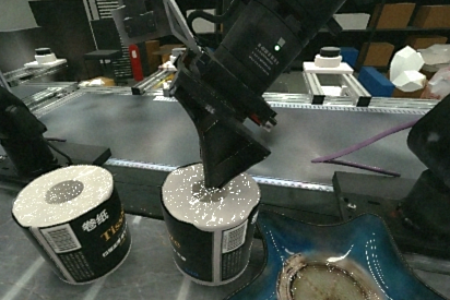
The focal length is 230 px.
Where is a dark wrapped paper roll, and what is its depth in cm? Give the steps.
Position in the image: (220, 255)
Opposite edges: (164, 215), (254, 232)
Apparent size = √((254 − 164)² + (232 − 215)²) = 92 px
Actual size ≈ 9.3 cm
Distance from the camera = focal length × actual size / apparent size = 230 × 9.3 / 92 = 23.2 cm
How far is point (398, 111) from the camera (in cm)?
61.9
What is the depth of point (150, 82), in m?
0.861
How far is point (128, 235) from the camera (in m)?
0.303
